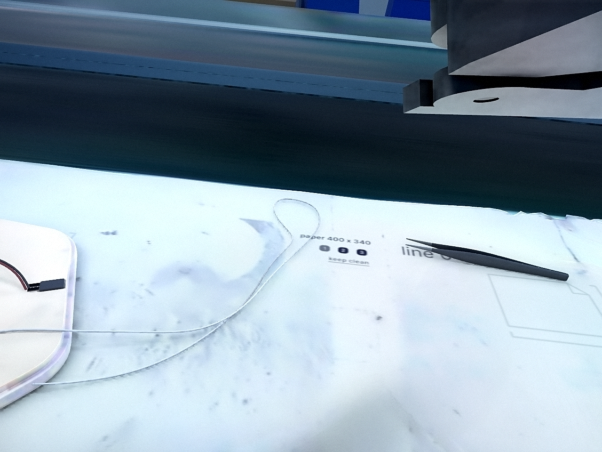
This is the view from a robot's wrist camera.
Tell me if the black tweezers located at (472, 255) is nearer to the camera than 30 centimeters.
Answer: no
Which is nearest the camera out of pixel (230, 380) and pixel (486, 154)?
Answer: pixel (230, 380)
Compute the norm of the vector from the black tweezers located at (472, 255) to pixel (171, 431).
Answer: 25.7 centimeters
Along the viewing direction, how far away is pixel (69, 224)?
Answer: 39.1 centimeters
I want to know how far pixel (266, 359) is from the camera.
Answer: 29.1 centimeters
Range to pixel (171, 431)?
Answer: 24.7 centimeters
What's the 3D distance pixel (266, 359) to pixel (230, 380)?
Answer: 2.6 centimeters
